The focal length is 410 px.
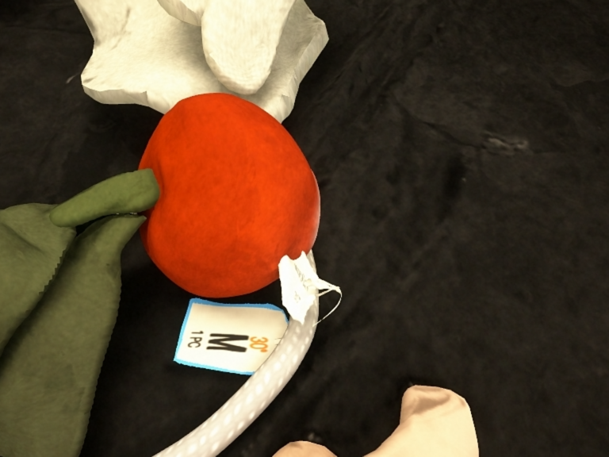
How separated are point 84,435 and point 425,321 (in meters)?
0.15

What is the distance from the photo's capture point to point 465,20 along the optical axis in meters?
0.31

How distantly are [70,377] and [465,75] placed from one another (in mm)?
282

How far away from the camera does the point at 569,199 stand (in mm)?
230

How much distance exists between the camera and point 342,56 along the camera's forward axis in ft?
0.94

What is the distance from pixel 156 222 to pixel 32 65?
19.1 centimetres

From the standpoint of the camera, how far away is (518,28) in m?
0.30

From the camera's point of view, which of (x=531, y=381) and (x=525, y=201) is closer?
(x=531, y=381)

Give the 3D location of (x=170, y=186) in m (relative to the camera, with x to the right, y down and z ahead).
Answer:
(-0.048, -0.015, 0.153)

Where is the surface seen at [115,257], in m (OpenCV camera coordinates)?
(-0.072, 0.011, 0.164)

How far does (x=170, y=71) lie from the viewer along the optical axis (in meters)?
0.21

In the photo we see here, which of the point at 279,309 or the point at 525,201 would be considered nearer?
the point at 279,309

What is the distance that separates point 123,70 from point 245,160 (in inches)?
4.82

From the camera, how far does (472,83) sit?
0.28 metres

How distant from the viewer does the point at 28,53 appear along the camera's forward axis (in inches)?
11.03

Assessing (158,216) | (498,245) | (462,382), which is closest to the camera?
(158,216)

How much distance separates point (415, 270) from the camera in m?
0.21
